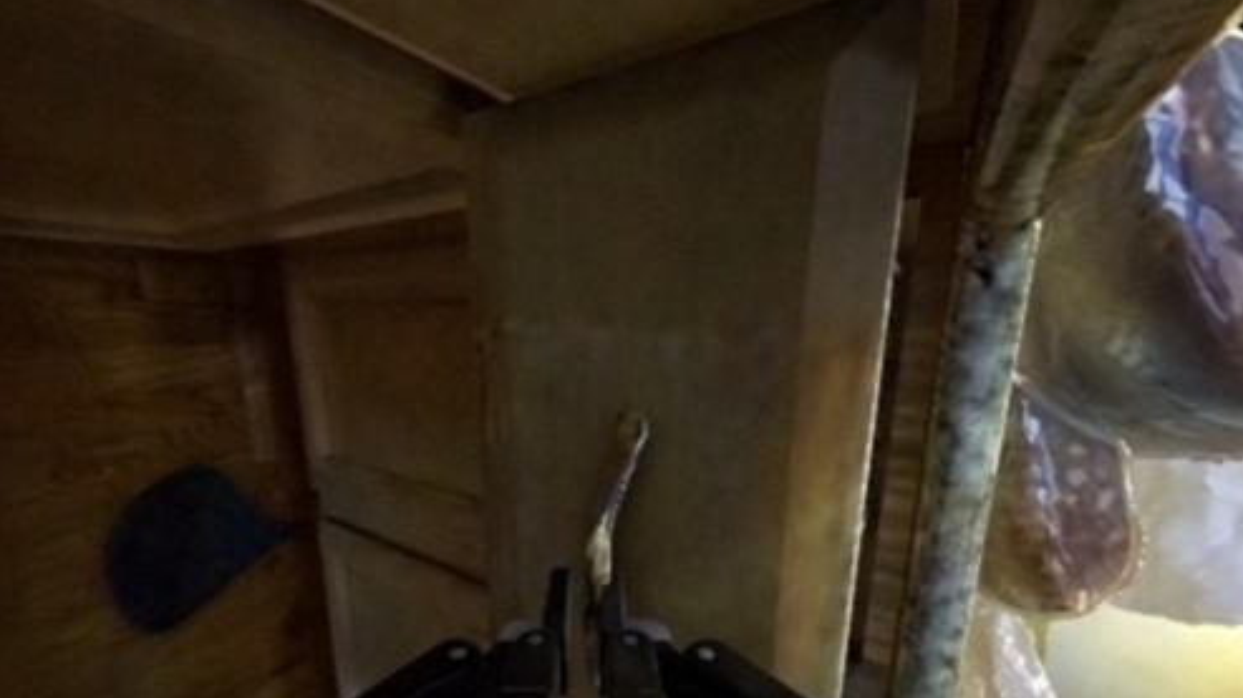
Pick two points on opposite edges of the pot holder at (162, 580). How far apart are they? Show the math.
Physical size ≈ 18.6 cm
Edges: (148, 491), (224, 588)
Size in the image = √((224 − 148)² + (588 − 491)²) = 123 px
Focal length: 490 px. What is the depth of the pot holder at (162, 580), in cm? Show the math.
Distance from the camera = focal length × physical size ÷ size in the image = 490 × 18.6 ÷ 123 = 74.1 cm
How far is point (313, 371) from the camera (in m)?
0.676
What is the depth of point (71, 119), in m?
0.223
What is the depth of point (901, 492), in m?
0.322
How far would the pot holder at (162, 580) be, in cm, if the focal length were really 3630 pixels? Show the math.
Distance from the camera = focal length × physical size ÷ size in the image = 3630 × 18.6 ÷ 123 = 548.9 cm
